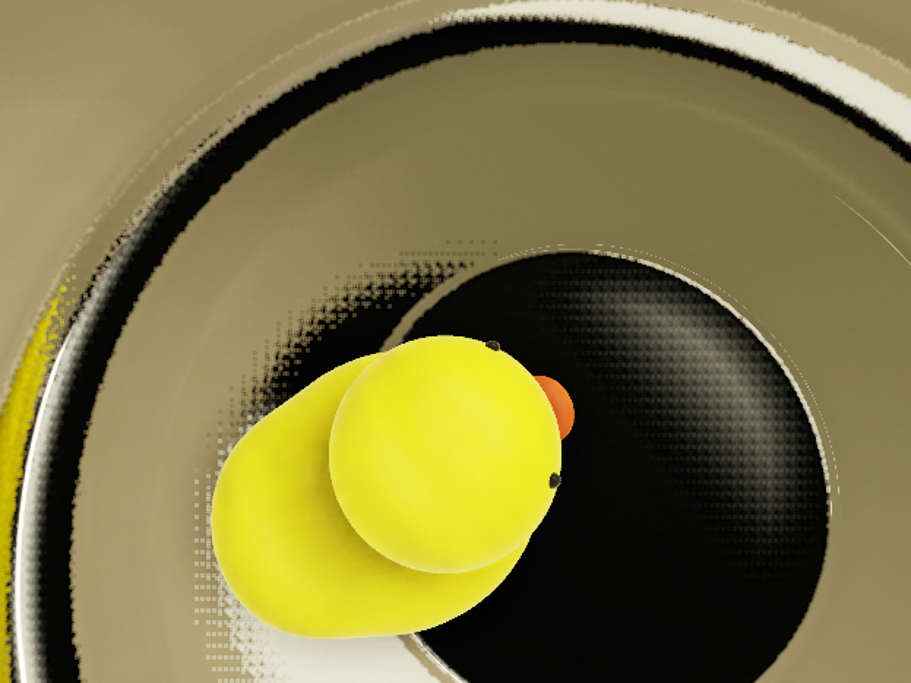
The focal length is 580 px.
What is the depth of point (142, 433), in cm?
10.1
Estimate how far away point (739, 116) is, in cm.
11.9
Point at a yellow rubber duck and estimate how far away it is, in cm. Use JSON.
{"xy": [360, 495], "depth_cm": 5.8}
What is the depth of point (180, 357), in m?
0.10
